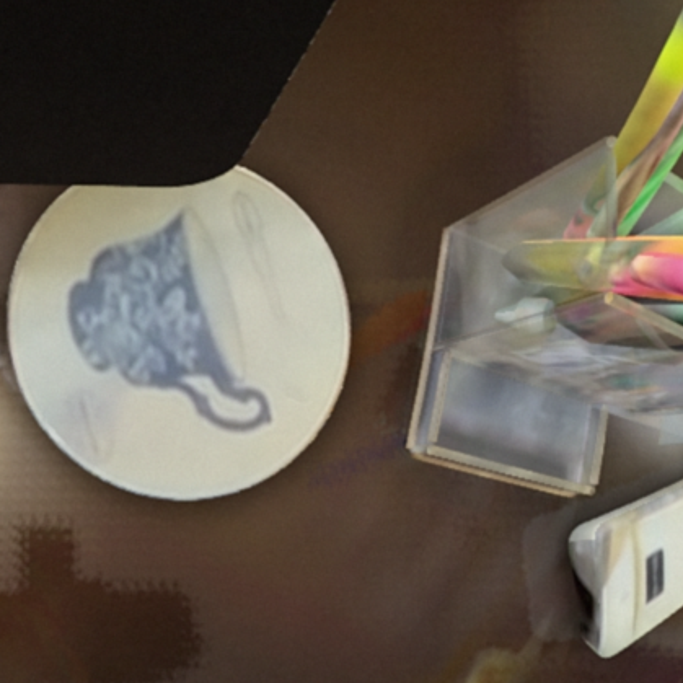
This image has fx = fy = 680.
Q1. When you look at this picture and think about how far things are from the camera, which would you say is nearer, pixel (30, 621) or pixel (302, 369)?
A1. pixel (30, 621)

Q2. The clear plastic desk organizer at (543, 354) — depth? Round it.
A2. 20cm

Q3. Let me know how far beyond the white round coaster at (163, 286) pixel (452, 502) sits along the viewing direction. Round it.
A3. 4cm

